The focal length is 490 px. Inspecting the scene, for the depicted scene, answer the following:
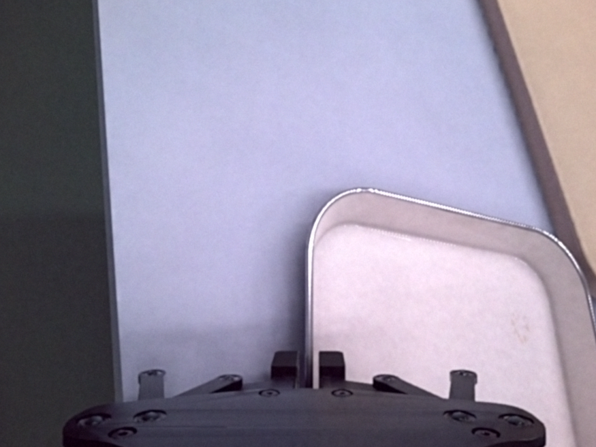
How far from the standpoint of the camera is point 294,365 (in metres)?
0.141

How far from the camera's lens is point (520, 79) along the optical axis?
0.280 m

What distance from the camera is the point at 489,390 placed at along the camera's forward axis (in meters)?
0.201

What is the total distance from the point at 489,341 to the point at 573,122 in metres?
0.175

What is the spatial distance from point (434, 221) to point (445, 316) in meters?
0.041

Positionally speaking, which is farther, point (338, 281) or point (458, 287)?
point (458, 287)

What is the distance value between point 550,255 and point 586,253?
0.026m

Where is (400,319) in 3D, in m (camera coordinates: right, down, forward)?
(0.042, 0.039, 0.194)

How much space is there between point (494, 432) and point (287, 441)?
3.7 cm

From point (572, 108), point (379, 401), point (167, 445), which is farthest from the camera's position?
point (572, 108)

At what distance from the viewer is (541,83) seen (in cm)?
30.4

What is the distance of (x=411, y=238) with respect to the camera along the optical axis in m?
0.212

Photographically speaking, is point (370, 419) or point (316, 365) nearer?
point (370, 419)

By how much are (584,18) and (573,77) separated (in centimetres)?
7.5

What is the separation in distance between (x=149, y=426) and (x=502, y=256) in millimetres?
193

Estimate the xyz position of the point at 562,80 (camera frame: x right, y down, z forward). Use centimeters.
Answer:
(17.5, -9.5, 31.7)

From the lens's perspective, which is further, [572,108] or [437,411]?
[572,108]

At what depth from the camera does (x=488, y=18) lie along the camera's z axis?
0.303 m

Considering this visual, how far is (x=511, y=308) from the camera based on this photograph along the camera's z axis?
0.223m

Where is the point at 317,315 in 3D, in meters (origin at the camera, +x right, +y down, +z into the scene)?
(0.007, 0.034, 0.179)

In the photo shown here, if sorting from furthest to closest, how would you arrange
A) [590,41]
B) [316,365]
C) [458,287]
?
[590,41], [458,287], [316,365]

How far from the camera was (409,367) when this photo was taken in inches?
7.40

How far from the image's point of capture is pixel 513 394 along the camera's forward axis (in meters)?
0.206
